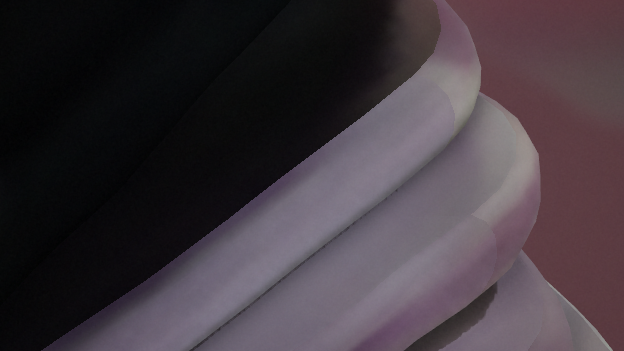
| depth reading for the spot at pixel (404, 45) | 0.597 meters. |
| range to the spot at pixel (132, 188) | 0.570 meters. |
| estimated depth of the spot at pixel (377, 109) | 0.588 meters. |
